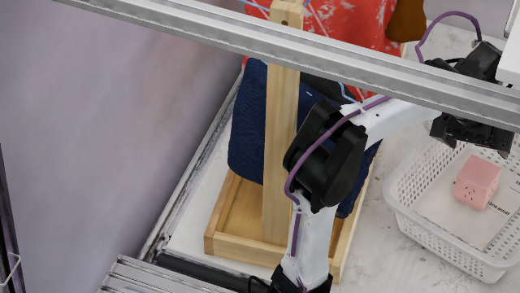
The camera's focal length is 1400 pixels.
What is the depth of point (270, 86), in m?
2.06
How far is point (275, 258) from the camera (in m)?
2.34
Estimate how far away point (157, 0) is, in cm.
146.2
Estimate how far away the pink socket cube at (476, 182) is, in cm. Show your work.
True size ≈ 8.4 cm
Opposite edges: (467, 204), (486, 160)
Size in the image = √((486 - 467)² + (204 - 160)²) = 48 px
Distance = focal length · true size / size in the image = 1400 · 8.4 / 48 = 245.0 cm
